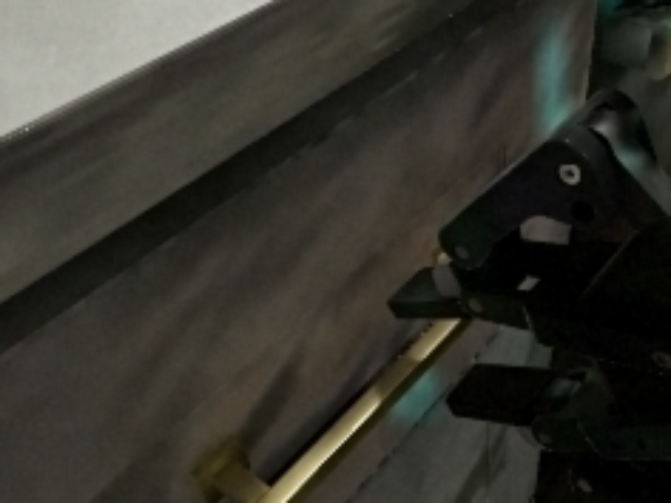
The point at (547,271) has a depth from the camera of 20.7 centimetres.
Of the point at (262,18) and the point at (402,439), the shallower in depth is the point at (262,18).
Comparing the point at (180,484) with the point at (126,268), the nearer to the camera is the point at (126,268).
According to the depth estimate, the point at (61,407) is 18.3 centimetres from the camera.
